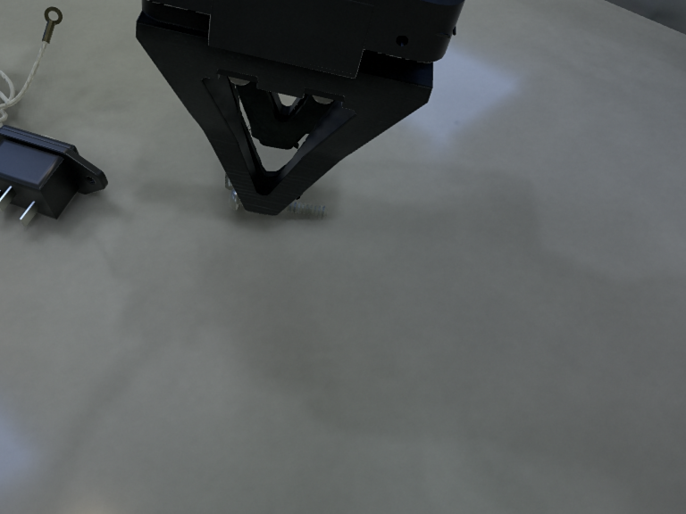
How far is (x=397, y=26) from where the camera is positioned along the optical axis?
0.140m

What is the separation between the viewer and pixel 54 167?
0.235m

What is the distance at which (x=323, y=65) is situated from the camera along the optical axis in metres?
0.148

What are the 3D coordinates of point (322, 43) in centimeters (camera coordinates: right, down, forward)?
(-0.4, -4.2, 14.4)

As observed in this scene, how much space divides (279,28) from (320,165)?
0.220 ft

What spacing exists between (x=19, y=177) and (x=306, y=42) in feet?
0.436

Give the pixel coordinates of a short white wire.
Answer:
(32, 73)

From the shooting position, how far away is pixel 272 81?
16.9 cm

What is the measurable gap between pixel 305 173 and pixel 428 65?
5.5 cm

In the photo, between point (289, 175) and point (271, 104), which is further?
point (271, 104)

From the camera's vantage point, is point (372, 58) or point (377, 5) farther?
point (372, 58)

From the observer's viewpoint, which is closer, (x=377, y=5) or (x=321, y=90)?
(x=377, y=5)

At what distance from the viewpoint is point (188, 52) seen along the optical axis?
0.163m

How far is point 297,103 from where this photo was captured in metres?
0.237

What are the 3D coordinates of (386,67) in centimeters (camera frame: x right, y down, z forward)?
(1.0, -4.3, 16.6)

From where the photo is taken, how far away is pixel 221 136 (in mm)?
201

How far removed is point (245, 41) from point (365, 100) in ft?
0.118

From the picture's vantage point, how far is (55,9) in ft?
0.910
